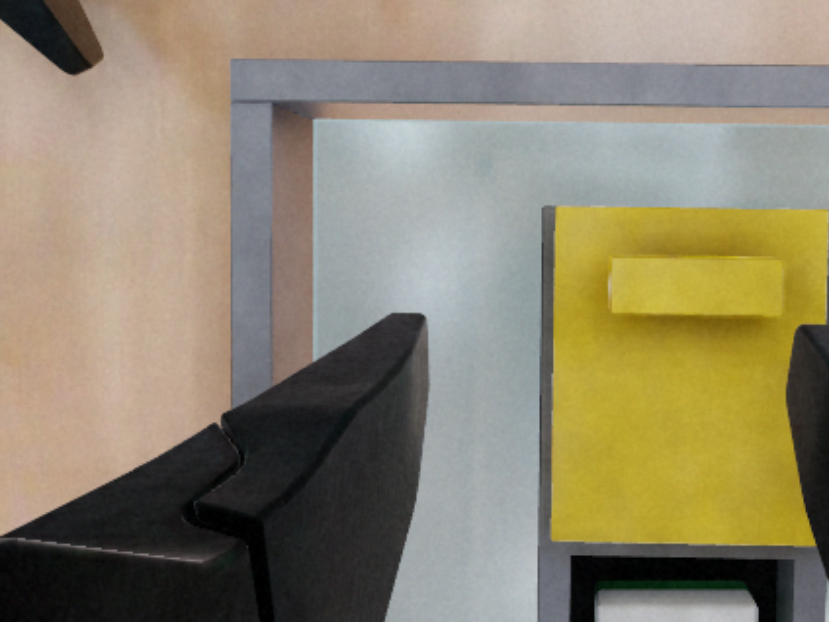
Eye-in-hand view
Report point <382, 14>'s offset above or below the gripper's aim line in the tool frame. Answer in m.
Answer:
It's 0.023 m up in the gripper's frame.
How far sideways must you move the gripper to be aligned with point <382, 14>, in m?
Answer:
My estimate is 0.042 m left.
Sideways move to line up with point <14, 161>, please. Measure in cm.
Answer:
11.4 cm left, roughly.
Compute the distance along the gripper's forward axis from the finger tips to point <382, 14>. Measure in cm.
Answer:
About 9.3 cm along the axis.
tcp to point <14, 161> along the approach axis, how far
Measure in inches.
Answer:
Around 3.2 in forward.
